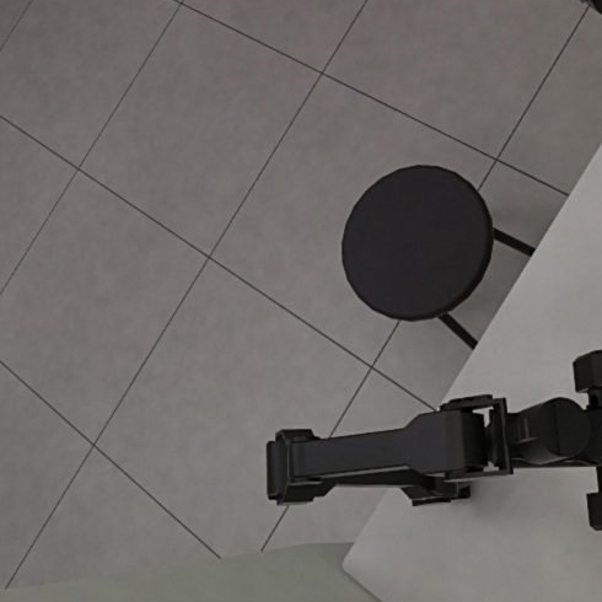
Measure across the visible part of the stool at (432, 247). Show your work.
Physical size ~ 30.6 cm
Opposite edges: (389, 318), (471, 184)
Size in the image = sqrt((471 - 389)**2 + (318 - 184)**2) = 157 px
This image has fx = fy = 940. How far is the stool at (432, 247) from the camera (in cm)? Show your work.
Depth = focal length * physical size / size in the image = 940 * 30.6 / 157 = 183.2 cm
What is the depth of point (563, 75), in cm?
234.1
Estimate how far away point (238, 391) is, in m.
2.449
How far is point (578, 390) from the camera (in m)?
1.045
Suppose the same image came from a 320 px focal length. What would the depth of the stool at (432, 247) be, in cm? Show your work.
Depth = focal length * physical size / size in the image = 320 * 30.6 / 157 = 62.4 cm
